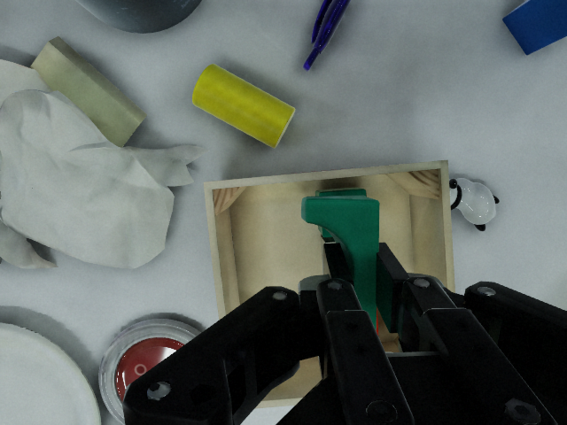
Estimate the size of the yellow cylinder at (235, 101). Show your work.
Actual span ≈ 6.1 cm
Endpoints: (197, 80), (286, 129)
Span in pixels = √((286 - 197)² + (129 - 80)²) = 102 px
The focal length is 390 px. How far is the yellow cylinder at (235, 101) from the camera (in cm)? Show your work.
Distance from the camera = focal length · actual span / span in pixels = 390 · 6.1 / 102 = 23.3 cm
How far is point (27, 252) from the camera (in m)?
0.26
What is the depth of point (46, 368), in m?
0.28
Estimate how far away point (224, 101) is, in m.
0.24
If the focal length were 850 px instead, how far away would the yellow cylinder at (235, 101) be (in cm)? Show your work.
Distance from the camera = focal length · actual span / span in pixels = 850 · 6.1 / 102 = 50.8 cm
